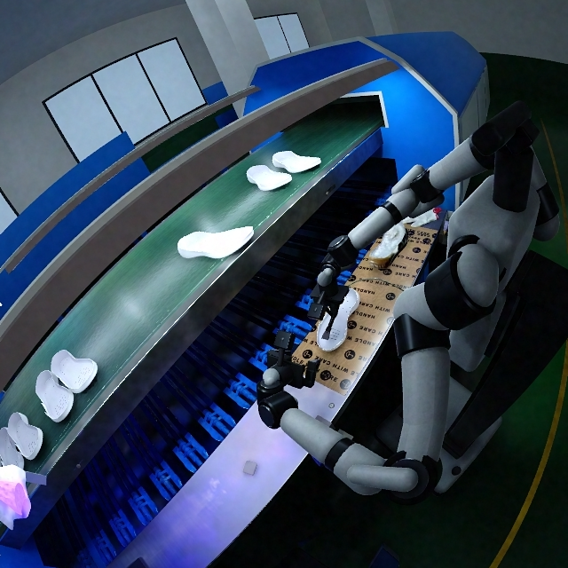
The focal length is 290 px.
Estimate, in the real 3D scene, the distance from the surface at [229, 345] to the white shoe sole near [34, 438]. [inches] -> 30.5 in
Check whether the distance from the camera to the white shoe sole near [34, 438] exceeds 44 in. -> No
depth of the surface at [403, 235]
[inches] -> 42.1 in
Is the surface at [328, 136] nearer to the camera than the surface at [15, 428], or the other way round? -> The surface at [15, 428]
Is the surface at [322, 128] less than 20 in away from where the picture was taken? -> No
